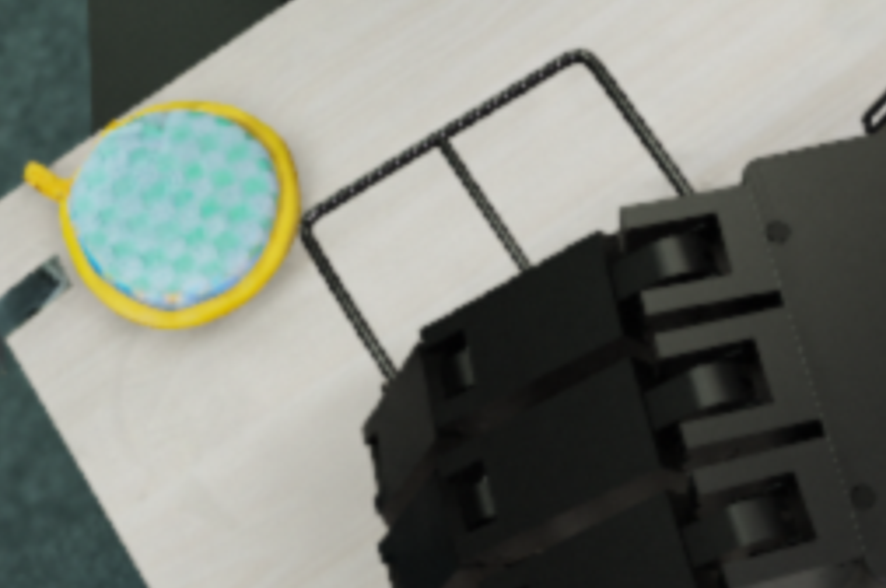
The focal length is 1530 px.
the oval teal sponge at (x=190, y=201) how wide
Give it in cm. The true width of the oval teal sponge at (x=190, y=201) is 12.3 cm.
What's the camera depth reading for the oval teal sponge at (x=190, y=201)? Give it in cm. The camera is separated from the oval teal sponge at (x=190, y=201) by 76.4 cm.
